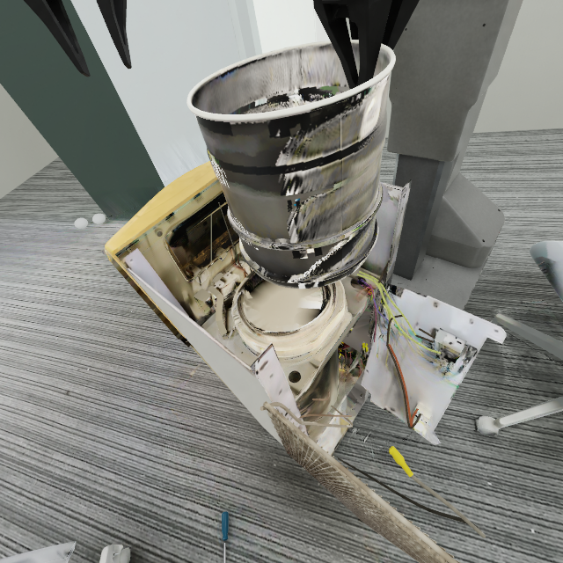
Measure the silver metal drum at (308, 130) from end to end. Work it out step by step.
True span: about 21.5 cm
Edge pixels: (279, 48), (358, 268)
Apparent span = sqrt((358 - 279)^2 + (268 - 48)^2) = 234 px
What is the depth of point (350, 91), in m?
0.162
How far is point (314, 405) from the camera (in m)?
0.608
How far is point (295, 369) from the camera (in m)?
0.460
